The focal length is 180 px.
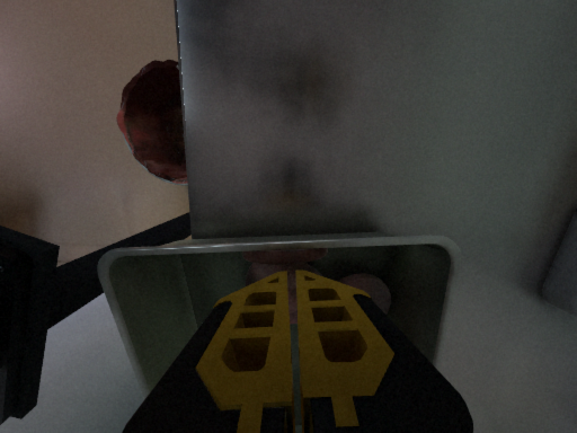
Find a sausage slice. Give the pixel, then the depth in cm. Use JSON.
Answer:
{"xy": [307, 254], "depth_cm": 9.9}

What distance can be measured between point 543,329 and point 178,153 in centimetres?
83.8

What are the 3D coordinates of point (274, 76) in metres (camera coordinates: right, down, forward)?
(-0.010, -0.099, 0.127)

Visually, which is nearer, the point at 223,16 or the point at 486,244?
the point at 223,16

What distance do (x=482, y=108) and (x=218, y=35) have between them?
0.197 meters

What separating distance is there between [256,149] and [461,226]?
0.186 metres

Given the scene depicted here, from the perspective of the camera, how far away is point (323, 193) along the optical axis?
0.147 metres

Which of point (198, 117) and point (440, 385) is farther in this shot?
point (198, 117)

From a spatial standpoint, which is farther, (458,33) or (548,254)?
(548,254)

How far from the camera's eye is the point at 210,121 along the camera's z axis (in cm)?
13.3

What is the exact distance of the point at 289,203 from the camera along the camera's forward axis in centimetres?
14.9

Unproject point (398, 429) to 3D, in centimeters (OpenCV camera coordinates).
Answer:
(1.7, 3.2, 2.7)

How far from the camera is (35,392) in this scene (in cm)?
19.5

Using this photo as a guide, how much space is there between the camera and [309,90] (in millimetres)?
129

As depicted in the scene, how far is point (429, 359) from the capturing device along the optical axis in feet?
0.411

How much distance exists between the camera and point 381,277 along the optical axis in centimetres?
16.4

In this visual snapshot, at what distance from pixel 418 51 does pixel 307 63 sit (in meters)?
0.078

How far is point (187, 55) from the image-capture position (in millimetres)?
123
